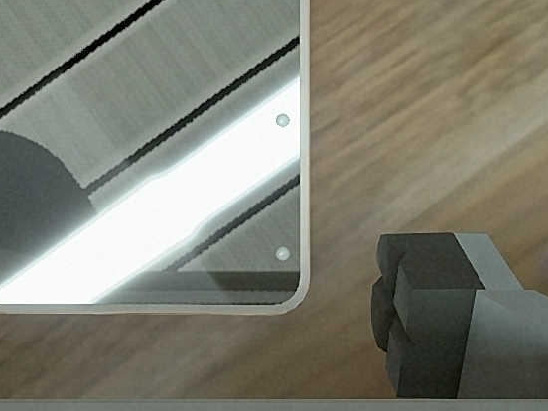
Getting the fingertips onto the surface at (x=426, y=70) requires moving 6.8 centimetres to the right, 0.0 centimetres up and 8.3 centimetres forward.
